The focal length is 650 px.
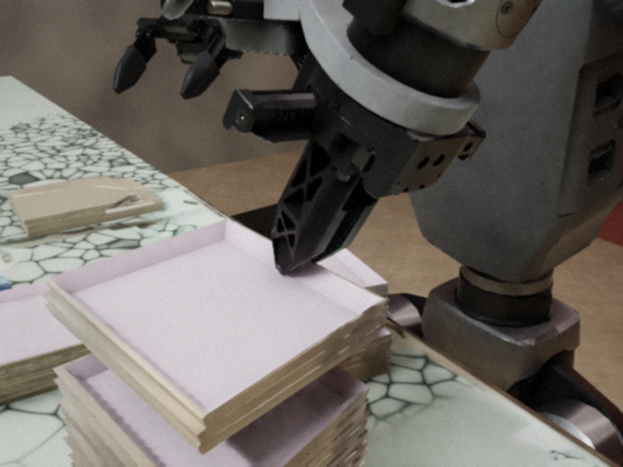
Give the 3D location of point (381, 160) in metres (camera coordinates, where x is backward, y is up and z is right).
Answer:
(-0.232, 0.026, 0.025)

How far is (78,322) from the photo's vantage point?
258 mm

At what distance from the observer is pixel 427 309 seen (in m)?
0.66

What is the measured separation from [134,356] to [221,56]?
0.46 meters

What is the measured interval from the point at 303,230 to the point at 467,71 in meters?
0.09

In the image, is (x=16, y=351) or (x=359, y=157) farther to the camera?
(x=16, y=351)

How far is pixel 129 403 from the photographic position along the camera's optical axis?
28.3 cm

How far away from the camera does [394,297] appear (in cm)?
73.5

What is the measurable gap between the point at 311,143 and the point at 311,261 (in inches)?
2.65

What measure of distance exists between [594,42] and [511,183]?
117 mm

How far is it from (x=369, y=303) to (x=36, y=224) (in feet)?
1.74

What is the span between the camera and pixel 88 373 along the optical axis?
0.30 m

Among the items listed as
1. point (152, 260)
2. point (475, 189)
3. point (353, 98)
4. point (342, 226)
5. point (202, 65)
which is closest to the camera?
point (353, 98)

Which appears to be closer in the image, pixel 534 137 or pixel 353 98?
pixel 353 98

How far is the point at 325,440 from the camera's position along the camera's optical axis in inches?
10.52

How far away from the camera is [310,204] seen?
0.26 metres

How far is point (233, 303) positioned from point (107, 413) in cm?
6.8

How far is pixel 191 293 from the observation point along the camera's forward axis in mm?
284

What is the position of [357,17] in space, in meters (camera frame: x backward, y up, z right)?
(-0.204, 0.068, 0.015)

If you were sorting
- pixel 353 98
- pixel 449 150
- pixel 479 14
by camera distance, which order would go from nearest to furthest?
1. pixel 479 14
2. pixel 353 98
3. pixel 449 150

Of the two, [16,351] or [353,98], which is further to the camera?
[16,351]

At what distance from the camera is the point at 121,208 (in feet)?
2.45

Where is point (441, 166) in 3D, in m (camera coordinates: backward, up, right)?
(-0.248, 0.026, 0.050)
